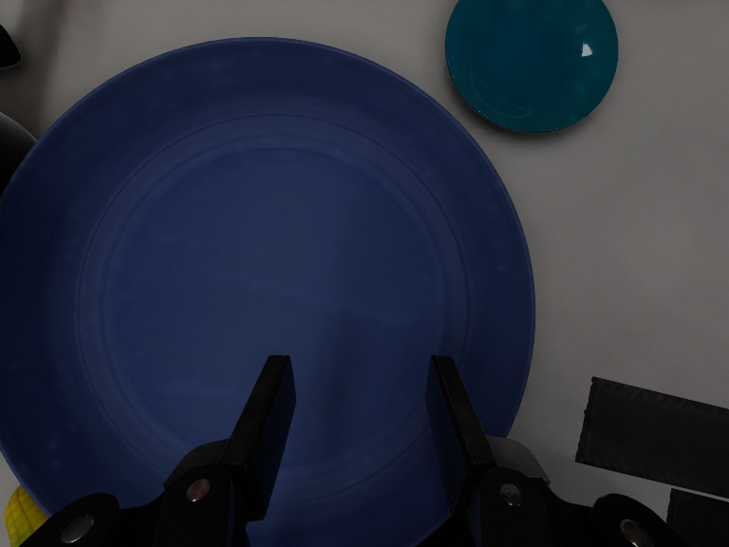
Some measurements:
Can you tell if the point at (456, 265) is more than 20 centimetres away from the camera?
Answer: no
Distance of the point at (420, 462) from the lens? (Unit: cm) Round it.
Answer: approx. 15 centimetres
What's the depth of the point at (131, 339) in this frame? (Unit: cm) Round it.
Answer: approx. 16 centimetres
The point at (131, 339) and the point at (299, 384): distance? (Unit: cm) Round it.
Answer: approx. 9 centimetres
